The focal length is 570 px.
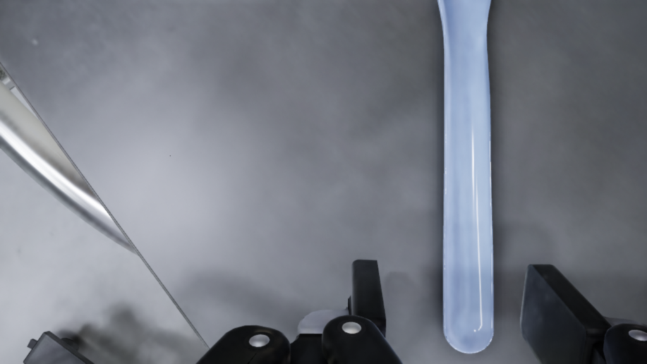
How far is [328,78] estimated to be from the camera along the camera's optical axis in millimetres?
203

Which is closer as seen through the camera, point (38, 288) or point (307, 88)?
point (307, 88)

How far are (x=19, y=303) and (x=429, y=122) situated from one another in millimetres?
1076

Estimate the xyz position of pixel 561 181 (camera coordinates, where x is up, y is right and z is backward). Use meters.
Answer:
(0.000, 0.082, -0.196)

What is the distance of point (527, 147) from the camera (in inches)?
7.79

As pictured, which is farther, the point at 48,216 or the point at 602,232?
the point at 48,216

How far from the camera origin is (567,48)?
0.664 ft

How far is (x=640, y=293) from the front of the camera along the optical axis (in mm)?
190

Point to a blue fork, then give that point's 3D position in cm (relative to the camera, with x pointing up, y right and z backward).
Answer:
(471, 189), at (-0.3, 5.0, -19.2)

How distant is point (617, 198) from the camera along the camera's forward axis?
0.638ft

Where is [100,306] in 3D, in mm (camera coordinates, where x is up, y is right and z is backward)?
(-231, -413, -1051)

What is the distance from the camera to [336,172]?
19.9 cm

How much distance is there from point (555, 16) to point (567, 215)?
0.07 metres

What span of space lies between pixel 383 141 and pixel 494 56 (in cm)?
5.0

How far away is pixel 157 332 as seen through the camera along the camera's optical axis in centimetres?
104.2

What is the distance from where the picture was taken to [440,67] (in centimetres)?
20.3

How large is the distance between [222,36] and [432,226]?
102 mm
